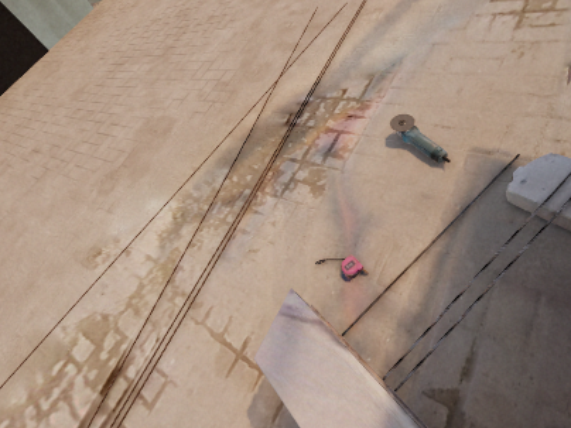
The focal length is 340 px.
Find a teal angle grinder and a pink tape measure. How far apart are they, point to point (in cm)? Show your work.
Teal angle grinder: at (430, 149), depth: about 132.9 cm
Pink tape measure: at (348, 266), depth: about 121.4 cm
Difference in the image plane: about 55.3 cm
Depth difference = 132.9 - 121.4 = 11.5 cm
Straight-line distance = sqrt(difference in the image plane^2 + depth difference^2) = sqrt(55.3^2 + 11.5^2) = 56.5 cm
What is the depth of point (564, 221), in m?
1.008
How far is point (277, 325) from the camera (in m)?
0.914
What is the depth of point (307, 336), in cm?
86.5
